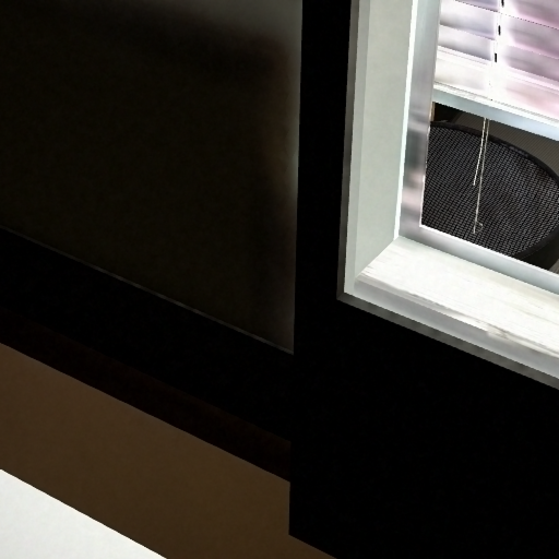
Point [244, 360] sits 7.8ft from the camera.
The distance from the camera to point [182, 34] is 6.8ft.
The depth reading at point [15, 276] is 8.7ft.
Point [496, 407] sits 6.2ft from the camera.
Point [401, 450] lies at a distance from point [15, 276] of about 3.2ft.
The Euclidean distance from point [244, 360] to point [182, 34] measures 2.0ft.
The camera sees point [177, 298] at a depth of 7.9ft.
